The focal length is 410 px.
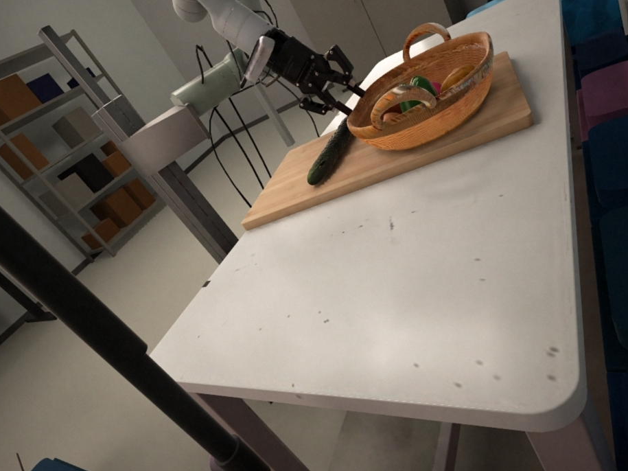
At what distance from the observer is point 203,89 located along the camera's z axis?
1124mm

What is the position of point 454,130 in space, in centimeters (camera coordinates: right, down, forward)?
(23.2, -17.4, 69.4)

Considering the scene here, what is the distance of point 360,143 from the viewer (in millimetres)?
887

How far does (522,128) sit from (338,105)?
0.356 m

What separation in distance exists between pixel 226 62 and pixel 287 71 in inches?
17.64

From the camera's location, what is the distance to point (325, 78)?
31.71 inches

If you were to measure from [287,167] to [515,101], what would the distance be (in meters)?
0.532

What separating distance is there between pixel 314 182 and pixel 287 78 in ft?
0.698

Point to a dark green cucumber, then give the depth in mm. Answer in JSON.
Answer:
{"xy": [334, 150], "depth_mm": 858}

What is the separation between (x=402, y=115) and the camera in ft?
2.120

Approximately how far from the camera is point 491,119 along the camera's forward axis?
65.4 cm

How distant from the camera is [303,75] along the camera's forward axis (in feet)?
2.686

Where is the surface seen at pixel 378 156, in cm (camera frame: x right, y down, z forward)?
(12.0, -14.7, 77.4)

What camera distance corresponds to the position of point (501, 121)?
2.073ft

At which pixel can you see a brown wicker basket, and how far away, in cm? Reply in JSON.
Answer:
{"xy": [366, 125], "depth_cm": 83.5}

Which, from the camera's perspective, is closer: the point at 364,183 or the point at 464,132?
the point at 464,132

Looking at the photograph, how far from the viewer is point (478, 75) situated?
2.089 ft

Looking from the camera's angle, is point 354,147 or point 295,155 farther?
point 295,155
